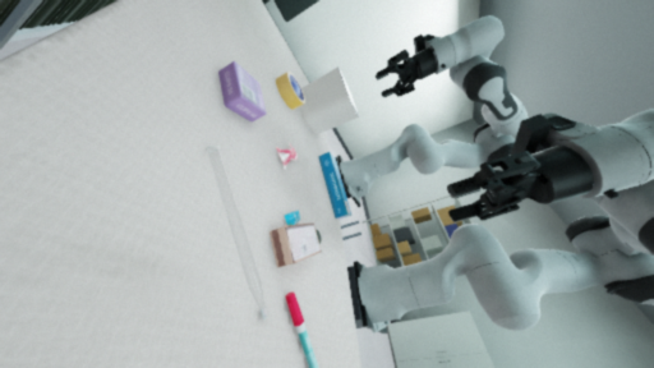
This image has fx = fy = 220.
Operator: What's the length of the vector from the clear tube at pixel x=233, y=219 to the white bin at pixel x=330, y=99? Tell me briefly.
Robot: Approximately 51.7 centimetres.
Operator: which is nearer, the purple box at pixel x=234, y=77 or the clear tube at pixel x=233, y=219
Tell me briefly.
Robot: Closer: the clear tube
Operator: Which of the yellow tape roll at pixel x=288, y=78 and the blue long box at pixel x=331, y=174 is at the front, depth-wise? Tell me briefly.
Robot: Looks like the yellow tape roll.
